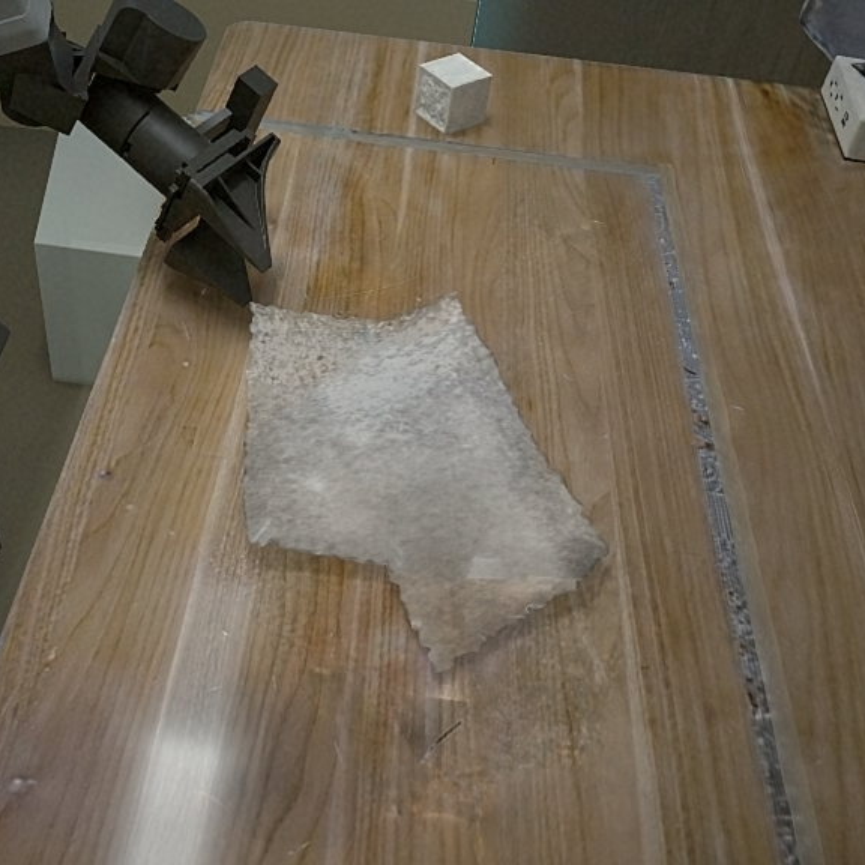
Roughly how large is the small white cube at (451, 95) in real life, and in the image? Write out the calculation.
Physical size ≈ 8.8 cm
Edges: (446, 135), (458, 52)
Apparent size = sqrt((458 - 446)^2 + (135 - 52)^2) = 84 px
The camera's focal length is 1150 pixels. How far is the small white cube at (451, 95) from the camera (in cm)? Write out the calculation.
Distance = focal length * physical size / apparent size = 1150 * 8.8 / 84 = 120.5 cm
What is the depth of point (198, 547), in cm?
76.9
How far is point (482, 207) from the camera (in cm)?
107.4
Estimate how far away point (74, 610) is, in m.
0.727
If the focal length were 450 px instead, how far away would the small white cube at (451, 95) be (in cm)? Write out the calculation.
Distance = focal length * physical size / apparent size = 450 * 8.8 / 84 = 47.1 cm
